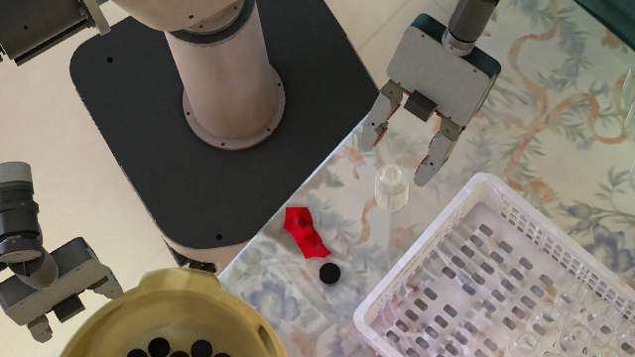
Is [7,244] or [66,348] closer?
[7,244]

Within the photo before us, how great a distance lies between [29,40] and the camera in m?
2.850

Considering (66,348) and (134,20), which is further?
(134,20)

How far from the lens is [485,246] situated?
3.288 meters

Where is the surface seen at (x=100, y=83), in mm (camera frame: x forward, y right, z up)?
(3839, -407, 178)

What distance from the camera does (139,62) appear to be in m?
3.845

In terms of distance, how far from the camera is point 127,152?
380.6 centimetres

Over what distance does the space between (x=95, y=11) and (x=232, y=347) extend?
0.690m

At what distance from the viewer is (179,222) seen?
12.371 ft

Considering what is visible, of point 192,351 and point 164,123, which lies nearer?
point 192,351

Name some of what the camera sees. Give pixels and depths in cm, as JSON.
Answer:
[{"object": "red cloth", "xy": [301, 225], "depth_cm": 329.3}, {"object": "white plastic crate", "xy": [480, 206], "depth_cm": 330.3}, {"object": "clear bottle", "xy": [392, 186], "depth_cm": 318.4}]

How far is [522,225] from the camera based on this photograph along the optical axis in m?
3.248

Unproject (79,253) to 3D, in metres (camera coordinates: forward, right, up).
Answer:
(2.810, -0.327, -0.103)

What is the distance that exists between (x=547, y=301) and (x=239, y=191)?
74.7cm

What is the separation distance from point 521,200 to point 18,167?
0.854m

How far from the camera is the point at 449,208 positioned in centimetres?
314.4

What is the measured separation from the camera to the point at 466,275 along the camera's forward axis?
3.278 m

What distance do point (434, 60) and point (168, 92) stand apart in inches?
39.70
